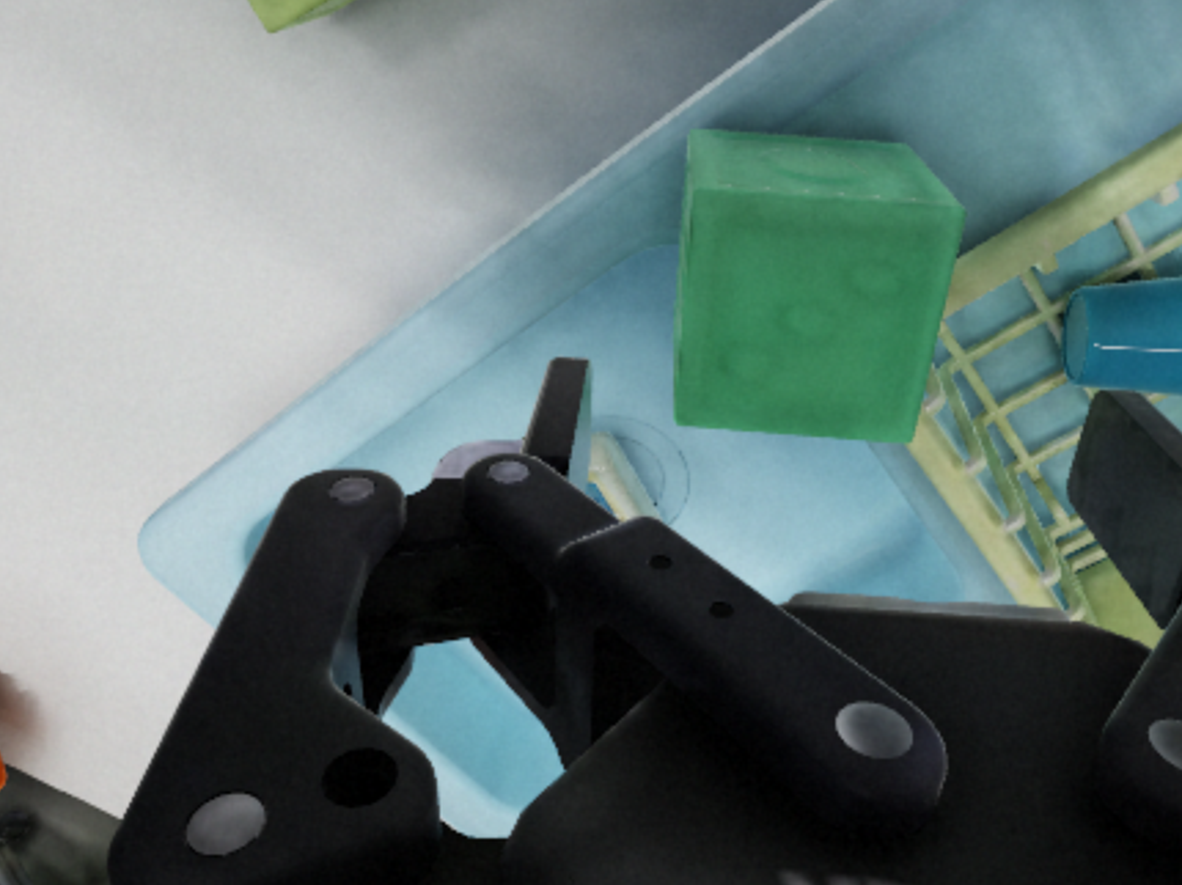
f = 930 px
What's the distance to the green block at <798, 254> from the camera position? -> It's 18.9 centimetres away.
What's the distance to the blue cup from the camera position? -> It's 27.2 centimetres away.
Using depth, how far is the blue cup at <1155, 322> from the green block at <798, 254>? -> They're about 14.6 centimetres apart.
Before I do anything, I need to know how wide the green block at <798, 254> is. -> Close to 5.6 centimetres.
